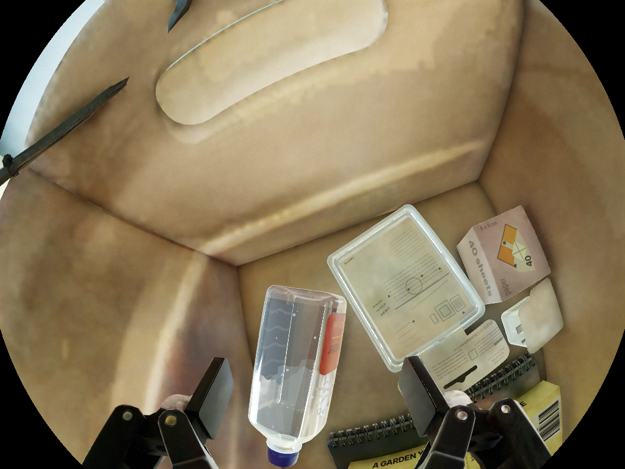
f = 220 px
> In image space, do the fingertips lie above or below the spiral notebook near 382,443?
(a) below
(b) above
b
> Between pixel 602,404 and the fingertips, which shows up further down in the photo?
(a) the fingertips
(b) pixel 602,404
b
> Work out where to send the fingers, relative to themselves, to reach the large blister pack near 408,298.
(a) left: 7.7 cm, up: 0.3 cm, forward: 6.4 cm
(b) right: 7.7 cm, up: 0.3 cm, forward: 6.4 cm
b
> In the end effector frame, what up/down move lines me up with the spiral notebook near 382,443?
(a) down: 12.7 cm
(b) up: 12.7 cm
a
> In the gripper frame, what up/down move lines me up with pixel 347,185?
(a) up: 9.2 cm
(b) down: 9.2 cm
a
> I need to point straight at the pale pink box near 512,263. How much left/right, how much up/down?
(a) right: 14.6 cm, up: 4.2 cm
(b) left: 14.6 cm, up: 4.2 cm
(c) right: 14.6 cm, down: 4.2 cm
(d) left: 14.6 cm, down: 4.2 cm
a
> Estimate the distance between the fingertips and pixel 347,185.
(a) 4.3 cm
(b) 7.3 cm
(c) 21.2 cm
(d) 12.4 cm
d
